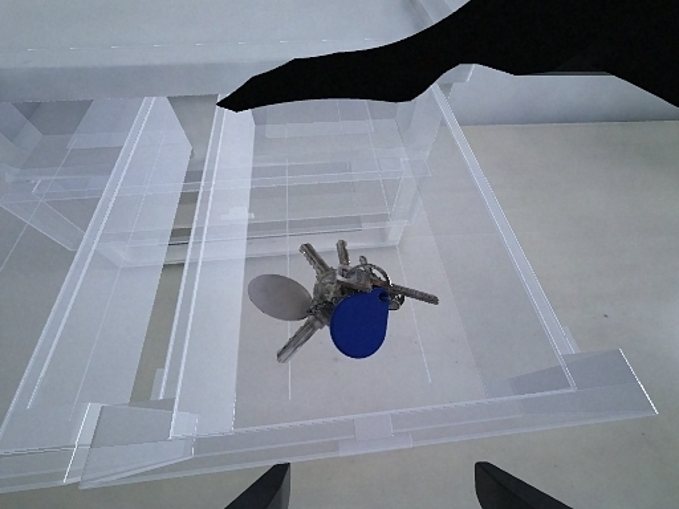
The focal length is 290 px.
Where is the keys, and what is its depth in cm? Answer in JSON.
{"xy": [340, 290], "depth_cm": 16.0}
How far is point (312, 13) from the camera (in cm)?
19.3
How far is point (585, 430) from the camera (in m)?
0.271
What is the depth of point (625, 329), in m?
0.322
